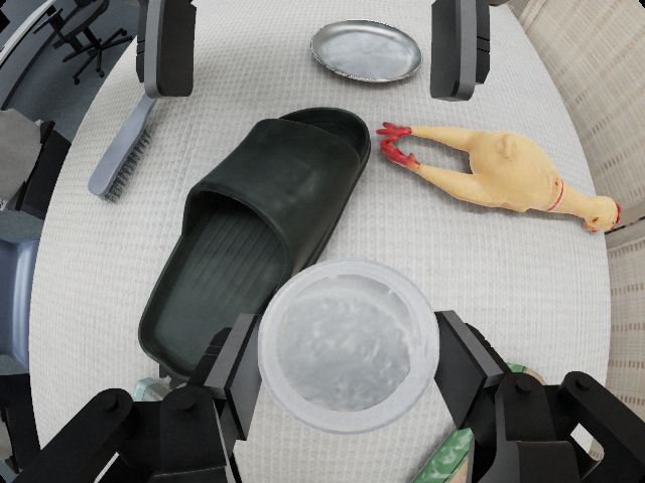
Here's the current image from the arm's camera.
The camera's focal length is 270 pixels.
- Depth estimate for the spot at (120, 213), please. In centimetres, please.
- approx. 24.1 centimetres
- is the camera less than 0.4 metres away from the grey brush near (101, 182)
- yes
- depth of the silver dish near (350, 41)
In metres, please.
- approx. 0.295 metres
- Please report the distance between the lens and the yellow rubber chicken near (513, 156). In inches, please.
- approx. 7.2 inches
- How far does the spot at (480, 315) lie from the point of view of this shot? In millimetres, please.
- approx. 212 millimetres
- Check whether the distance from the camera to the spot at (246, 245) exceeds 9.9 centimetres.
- yes
